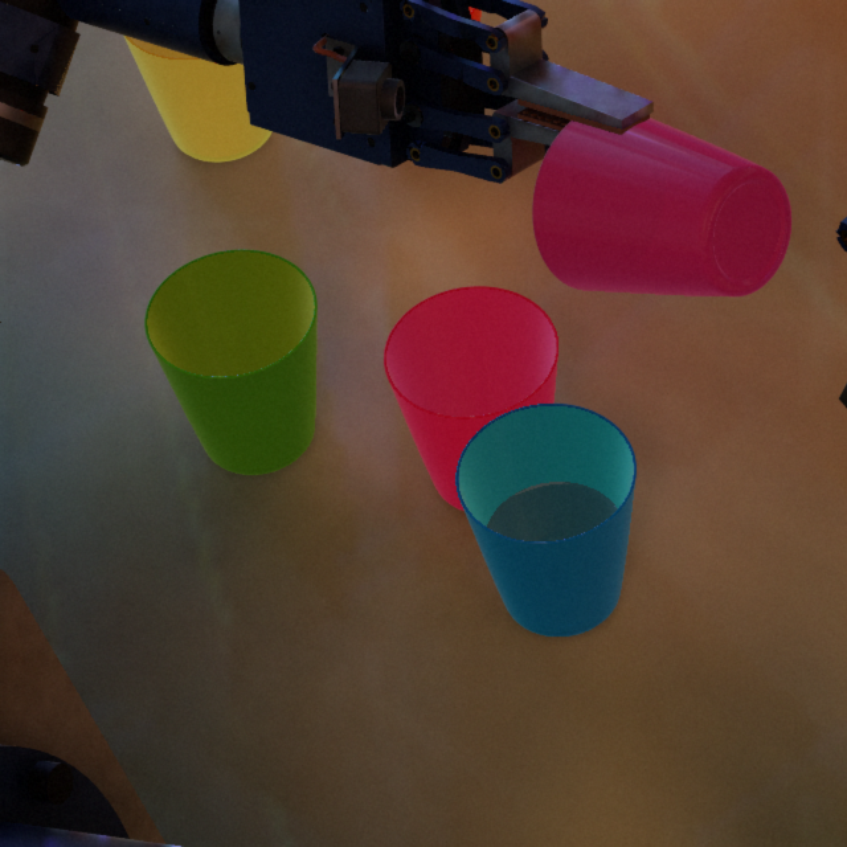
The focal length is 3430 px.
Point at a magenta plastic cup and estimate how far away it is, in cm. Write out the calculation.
Location: (586, 196)
Opposite edges: (533, 200), (791, 213)
Size in pixels = sqrt((791 - 533)**2 + (213 - 200)**2) = 258 px
Physical size ~ 10.5 cm
Depth = focal length * physical size / size in pixels = 3430 * 10.5 / 258 = 139.6 cm
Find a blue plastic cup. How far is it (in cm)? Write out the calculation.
Location: (549, 549)
Opposite edges: (518, 408), (606, 618)
Size in pixels = sqrt((606 - 518)**2 + (618 - 408)**2) = 228 px
Physical size ~ 10.0 cm
Depth = focal length * physical size / size in pixels = 3430 * 10.0 / 228 = 150.4 cm
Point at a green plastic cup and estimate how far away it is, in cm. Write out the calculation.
Location: (245, 404)
Opposite edges: (202, 256), (301, 455)
Size in pixels = sqrt((301 - 202)**2 + (455 - 256)**2) = 222 px
Physical size ~ 10.2 cm
Depth = focal length * physical size / size in pixels = 3430 * 10.2 / 222 = 157.6 cm
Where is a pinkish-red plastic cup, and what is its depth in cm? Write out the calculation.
Location: (485, 376)
Opposite edges: (413, 437), (528, 299)
Size in pixels = sqrt((528 - 413)**2 + (437 - 299)**2) = 180 px
Physical size ~ 8.1 cm
Depth = focal length * physical size / size in pixels = 3430 * 8.1 / 180 = 154.3 cm
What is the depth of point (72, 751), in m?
0.85
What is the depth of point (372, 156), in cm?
145.0
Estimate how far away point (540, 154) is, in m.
1.43
